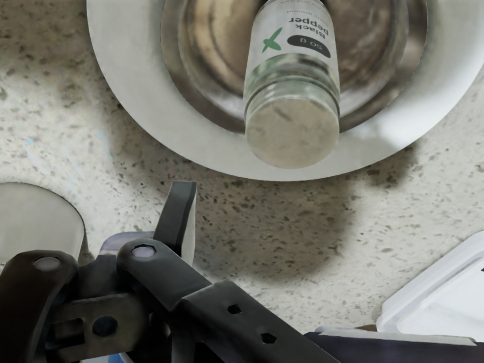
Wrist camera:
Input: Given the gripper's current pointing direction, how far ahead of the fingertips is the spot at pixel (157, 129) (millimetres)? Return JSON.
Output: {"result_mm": 182}
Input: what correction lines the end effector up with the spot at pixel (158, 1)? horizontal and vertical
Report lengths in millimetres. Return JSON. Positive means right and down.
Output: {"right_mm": -78, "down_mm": -42}
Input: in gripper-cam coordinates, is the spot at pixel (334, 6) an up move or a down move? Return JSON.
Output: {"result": "up"}
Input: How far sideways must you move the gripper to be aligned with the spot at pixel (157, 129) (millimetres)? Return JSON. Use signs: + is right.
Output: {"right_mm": -87}
